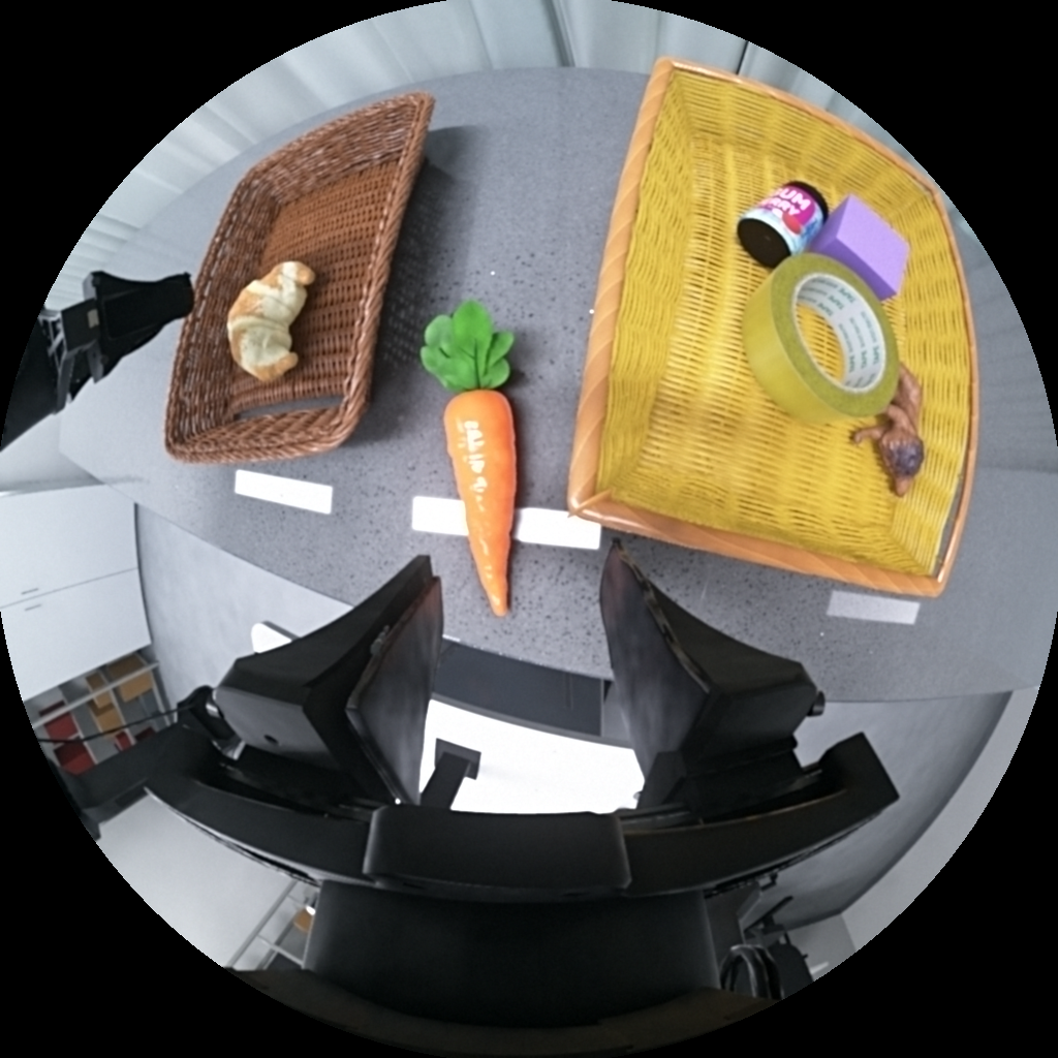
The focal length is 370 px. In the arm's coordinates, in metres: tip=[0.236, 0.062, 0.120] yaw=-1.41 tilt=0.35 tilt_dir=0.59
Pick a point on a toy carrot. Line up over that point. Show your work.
Toy carrot: at (478, 474)
Going straight down, the gripper lands at: (552, 528)
Offset right in the image ≈ -0.038 m
Offset up in the image ≈ 0.034 m
Image right, in the arm's axes = (cos(yaw), sin(yaw)) = (cos(-1.41), sin(-1.41)) = (0.160, -0.987)
Image up, in the arm's axes = (-sin(yaw), cos(yaw)) = (0.987, 0.160)
Move = offset right × image right + offset up × image up = -0.038 × (0.160, -0.987) + 0.034 × (0.987, 0.160) = (0.027, 0.043) m
Target = tip + move = (0.236, 0.062) + (0.027, 0.043) = (0.263, 0.105) m
Length of the move = √(0.027² + 0.043²) = 0.051 m
Lined up before moving (within 0.02 m)? 0.051 ≥ 0.02, so no
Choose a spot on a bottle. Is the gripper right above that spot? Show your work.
Bottle: at (781, 226)
Going straight down, the gripper lands at: (552, 528)
Offset right in the image ≈ 0.149 m
Offset up in the image ≈ 0.198 m
Image right, in the arm's axes = (cos(yaw), sin(yaw)) = (cos(-1.41), sin(-1.41)) = (0.160, -0.987)
Image up, in the arm's axes = (-sin(yaw), cos(yaw)) = (0.987, 0.160)
Move = offset right × image right + offset up × image up = 0.149 × (0.160, -0.987) + 0.198 × (0.987, 0.160) = (0.219, -0.115) m
Target = tip + move = (0.236, 0.062) + (0.219, -0.115) = (0.455, -0.053) m
Length of the move = √(0.219² + (-0.115)²) = 0.247 m
Lined up (within 0.02 m)? 0.247 ≥ 0.02, so no
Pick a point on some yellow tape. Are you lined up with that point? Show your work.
Yellow tape: at (852, 309)
Going straight down, the gripper lands at: (552, 528)
Offset right in the image ≈ 0.207 m
Offset up in the image ≈ 0.157 m
Image right, in the arm's axes = (cos(yaw), sin(yaw)) = (cos(-1.41), sin(-1.41)) = (0.160, -0.987)
Image up, in the arm's axes = (-sin(yaw), cos(yaw)) = (0.987, 0.160)
Move = offset right × image right + offset up × image up = 0.207 × (0.160, -0.987) + 0.157 × (0.987, 0.160) = (0.188, -0.179) m
Target = tip + move = (0.236, 0.062) + (0.188, -0.179) = (0.424, -0.117) m
Length of the move = √(0.188² + (-0.179)²) = 0.260 m
Lined up (within 0.02 m)? 0.260 ≥ 0.02, so no
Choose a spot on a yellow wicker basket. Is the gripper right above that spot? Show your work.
Yellow wicker basket: at (622, 478)
Going straight down, the gripper lands at: (552, 528)
Offset right in the image ≈ 0.041 m
Offset up in the image ≈ 0.032 m
Image right, in the arm's axes = (cos(yaw), sin(yaw)) = (cos(-1.41), sin(-1.41)) = (0.160, -0.987)
Image up, in the arm's axes = (-sin(yaw), cos(yaw)) = (0.987, 0.160)
Move = offset right × image right + offset up × image up = 0.041 × (0.160, -0.987) + 0.032 × (0.987, 0.160) = (0.038, -0.035) m
Target = tip + move = (0.236, 0.062) + (0.038, -0.035) = (0.274, 0.027) m
Length of the move = √(0.038² + (-0.035)²) = 0.052 m
Lined up (within 0.02 m)? 0.052 ≥ 0.02, so no
